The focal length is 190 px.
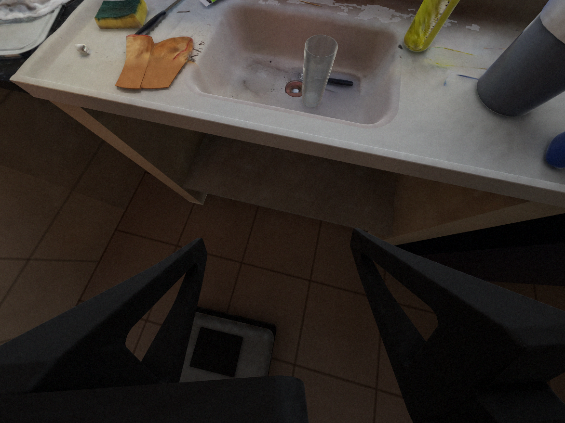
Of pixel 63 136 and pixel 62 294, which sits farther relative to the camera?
pixel 62 294

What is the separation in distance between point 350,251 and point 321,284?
263mm

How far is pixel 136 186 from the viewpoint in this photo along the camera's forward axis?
1.274m

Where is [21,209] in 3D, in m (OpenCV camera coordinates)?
(-1.059, -0.013, 0.760)

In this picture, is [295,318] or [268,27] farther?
[295,318]

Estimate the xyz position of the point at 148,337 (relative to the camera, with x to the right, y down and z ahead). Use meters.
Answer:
(-0.722, 0.669, 1.044)

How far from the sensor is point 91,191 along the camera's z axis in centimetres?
100.3

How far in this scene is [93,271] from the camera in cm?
113.0

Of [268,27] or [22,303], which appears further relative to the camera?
[22,303]

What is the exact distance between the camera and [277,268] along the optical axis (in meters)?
1.147

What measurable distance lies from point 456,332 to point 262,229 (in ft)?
3.837

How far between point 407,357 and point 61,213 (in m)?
1.377

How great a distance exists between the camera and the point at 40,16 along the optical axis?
0.427 m

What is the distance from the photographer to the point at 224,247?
1177mm

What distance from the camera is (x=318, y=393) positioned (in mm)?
990

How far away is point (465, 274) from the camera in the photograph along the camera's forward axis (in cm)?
6.3

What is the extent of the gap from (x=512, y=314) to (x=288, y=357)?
48.23 inches
